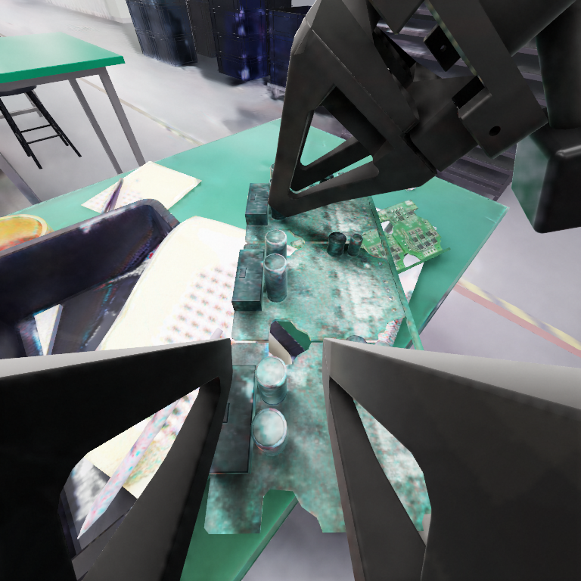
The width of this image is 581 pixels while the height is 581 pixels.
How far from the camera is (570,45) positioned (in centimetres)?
8.4

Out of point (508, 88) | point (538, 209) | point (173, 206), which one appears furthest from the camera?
point (173, 206)

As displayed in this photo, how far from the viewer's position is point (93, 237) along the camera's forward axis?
249 millimetres

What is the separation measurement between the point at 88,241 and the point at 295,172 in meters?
0.22

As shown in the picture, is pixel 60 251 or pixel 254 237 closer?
pixel 254 237

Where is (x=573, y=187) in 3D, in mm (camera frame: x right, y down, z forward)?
(114, -41, 103)

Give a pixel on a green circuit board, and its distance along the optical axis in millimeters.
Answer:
(420, 234), 312 millimeters

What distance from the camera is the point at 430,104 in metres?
0.09

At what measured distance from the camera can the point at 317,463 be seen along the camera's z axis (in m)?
0.08

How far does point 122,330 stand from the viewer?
0.21 m

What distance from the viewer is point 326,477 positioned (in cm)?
8.2

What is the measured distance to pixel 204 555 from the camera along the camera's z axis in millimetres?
158

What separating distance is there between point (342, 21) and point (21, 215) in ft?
1.24

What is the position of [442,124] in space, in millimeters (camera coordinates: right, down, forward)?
(49, -54, 83)

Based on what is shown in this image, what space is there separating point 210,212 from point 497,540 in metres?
0.40

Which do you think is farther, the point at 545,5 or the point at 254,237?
the point at 254,237

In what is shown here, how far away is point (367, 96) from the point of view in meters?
0.08

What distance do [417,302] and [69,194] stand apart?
51.1 centimetres
